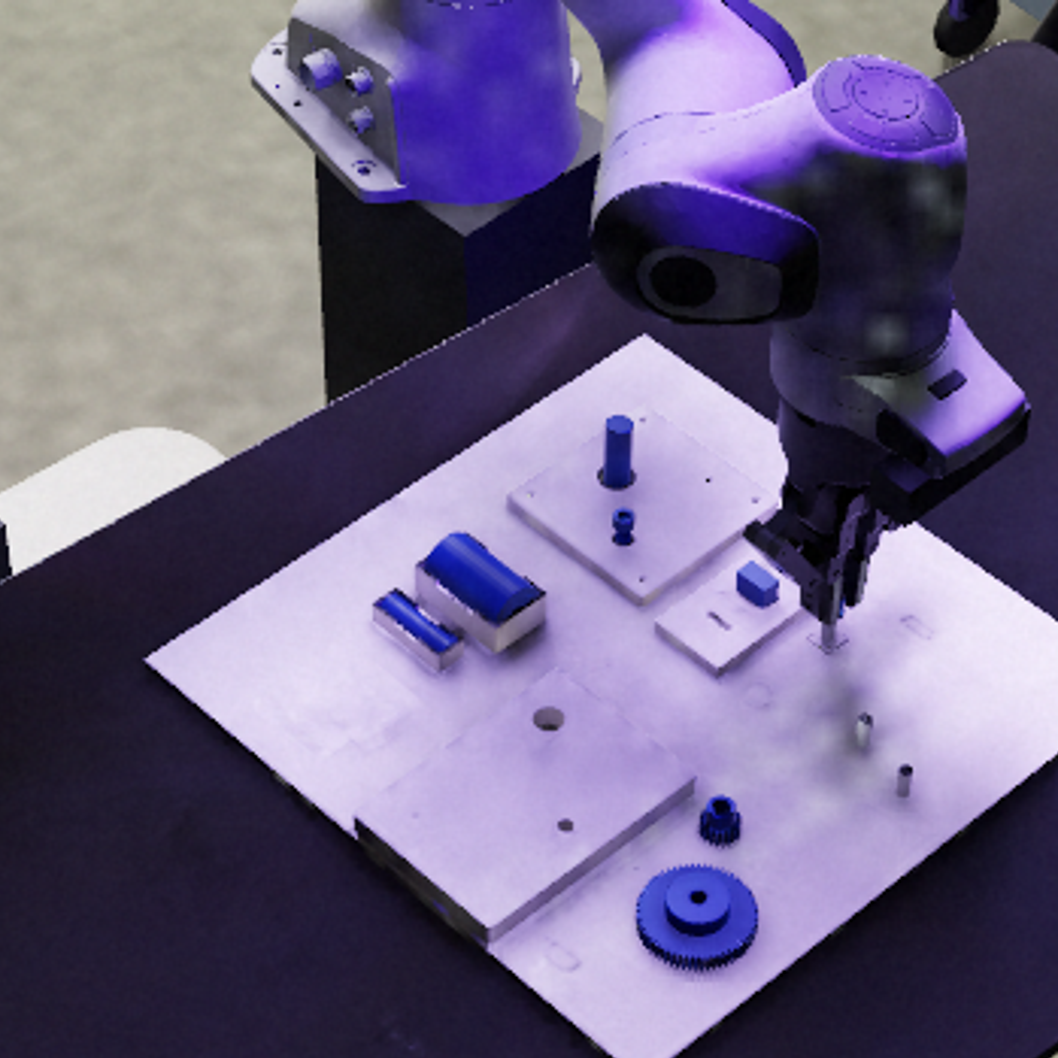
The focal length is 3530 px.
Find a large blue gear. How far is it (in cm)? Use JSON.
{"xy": [713, 917], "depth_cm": 177.2}
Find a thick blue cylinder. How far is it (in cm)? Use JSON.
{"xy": [495, 589], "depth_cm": 191.2}
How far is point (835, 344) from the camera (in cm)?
171.8
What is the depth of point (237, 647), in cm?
192.6
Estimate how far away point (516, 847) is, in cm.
181.2
